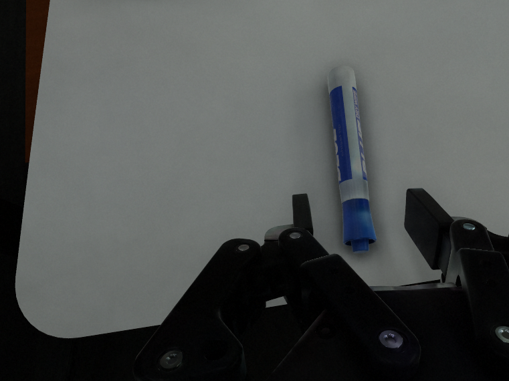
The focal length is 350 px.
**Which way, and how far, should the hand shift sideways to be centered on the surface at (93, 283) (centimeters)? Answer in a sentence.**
I need to move sideways to line up with the surface at (93, 283), and the move is 14.7 cm to the left.

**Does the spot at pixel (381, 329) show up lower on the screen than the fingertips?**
Yes.

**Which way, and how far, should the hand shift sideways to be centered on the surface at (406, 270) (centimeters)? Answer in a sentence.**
I need to move sideways to line up with the surface at (406, 270), and the move is 3.5 cm to the right.

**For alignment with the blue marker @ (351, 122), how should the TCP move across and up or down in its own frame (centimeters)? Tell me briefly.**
It's 0.6 cm to the right and 2.9 cm up.

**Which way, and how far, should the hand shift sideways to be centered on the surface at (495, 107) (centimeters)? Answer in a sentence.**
I need to move sideways to line up with the surface at (495, 107), and the move is 10.8 cm to the right.

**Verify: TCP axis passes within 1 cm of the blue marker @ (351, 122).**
no

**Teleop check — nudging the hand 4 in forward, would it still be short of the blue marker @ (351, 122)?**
no

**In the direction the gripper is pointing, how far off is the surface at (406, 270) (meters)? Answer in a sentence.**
To be level with the surface at (406, 270), the gripper must still advance 0.009 m.

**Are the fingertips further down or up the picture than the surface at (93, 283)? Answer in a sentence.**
In the picture, the fingertips appear further up.

